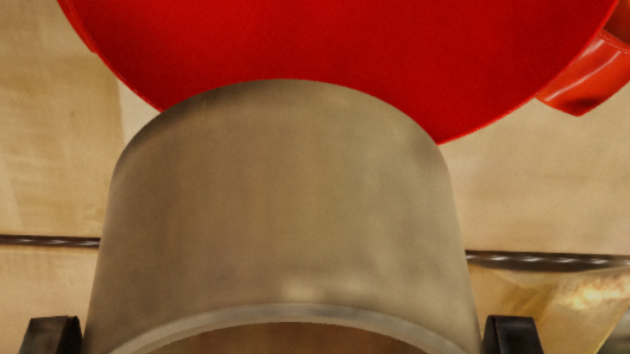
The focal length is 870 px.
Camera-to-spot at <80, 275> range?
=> 44.5 cm.
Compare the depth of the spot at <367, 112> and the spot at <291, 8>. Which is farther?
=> The spot at <291, 8>.
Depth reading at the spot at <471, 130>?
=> 24.6 cm.
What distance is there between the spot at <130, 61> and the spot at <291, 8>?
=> 6.8 cm.
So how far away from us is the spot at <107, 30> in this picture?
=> 22.6 cm.
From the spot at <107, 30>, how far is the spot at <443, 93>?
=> 9.9 cm.
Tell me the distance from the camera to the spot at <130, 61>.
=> 23.2 cm.
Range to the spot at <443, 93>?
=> 25.9 cm.
